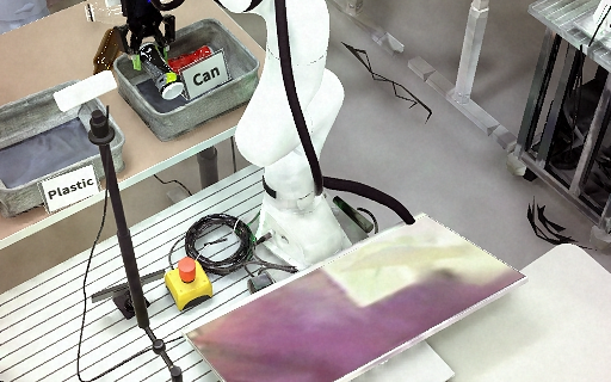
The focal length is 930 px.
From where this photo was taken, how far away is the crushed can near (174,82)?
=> 2.0 metres
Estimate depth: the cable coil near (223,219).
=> 2.1 metres
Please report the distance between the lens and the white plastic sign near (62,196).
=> 1.9 metres
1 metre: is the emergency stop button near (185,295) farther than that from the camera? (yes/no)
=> yes
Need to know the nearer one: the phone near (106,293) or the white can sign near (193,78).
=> the phone
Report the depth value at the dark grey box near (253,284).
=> 2.0 metres
